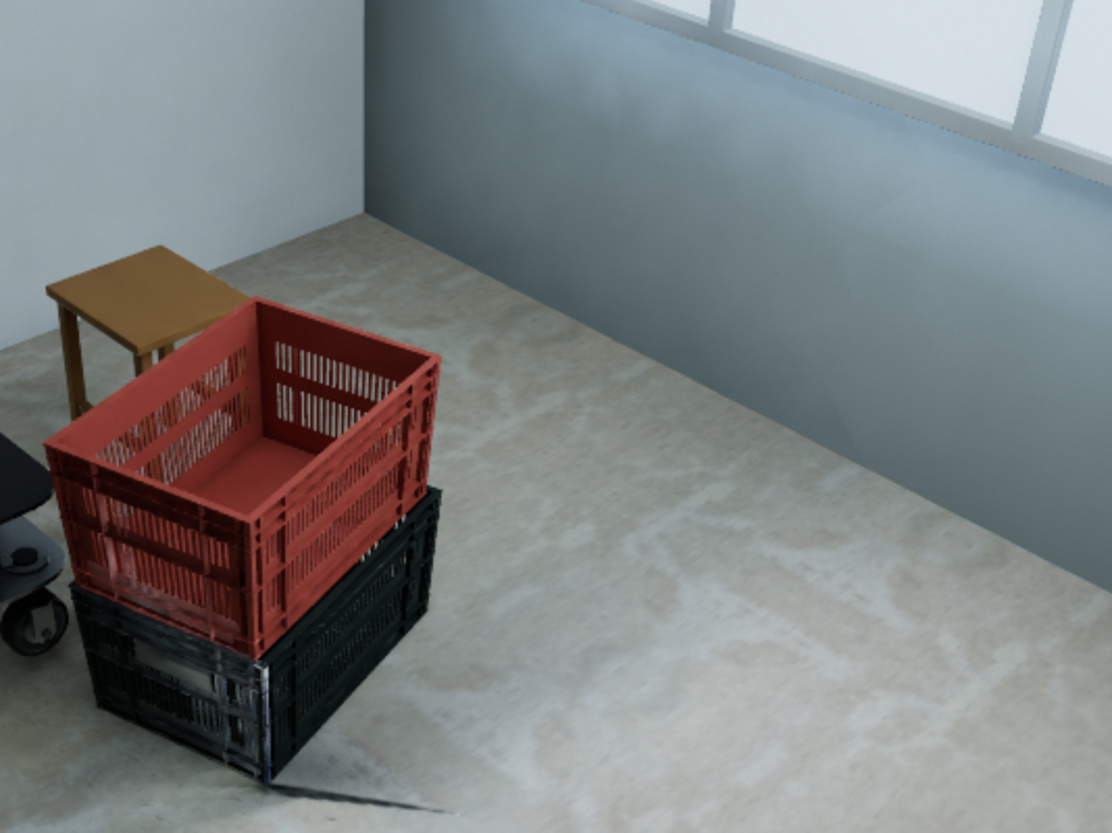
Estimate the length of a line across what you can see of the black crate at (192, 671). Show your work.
True span ≈ 66.9 cm
Opposite edges: (96, 702), (424, 614)
Span in pixels = √((424 - 96)² + (702 - 614)²) = 340 px
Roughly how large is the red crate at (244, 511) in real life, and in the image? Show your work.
True span ≈ 68.4 cm
Opposite edges: (104, 596), (373, 333)
Span in pixels = √((373 - 104)² + (596 - 333)²) = 376 px
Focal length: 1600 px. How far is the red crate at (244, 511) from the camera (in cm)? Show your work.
Depth = focal length · true span / span in pixels = 1600 · 68.4 / 376 = 291.1 cm
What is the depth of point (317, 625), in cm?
280.3
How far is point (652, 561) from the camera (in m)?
3.42
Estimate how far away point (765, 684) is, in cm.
311.2
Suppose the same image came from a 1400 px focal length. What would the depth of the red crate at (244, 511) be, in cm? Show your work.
Depth = focal length · true span / span in pixels = 1400 · 68.4 / 376 = 254.7 cm
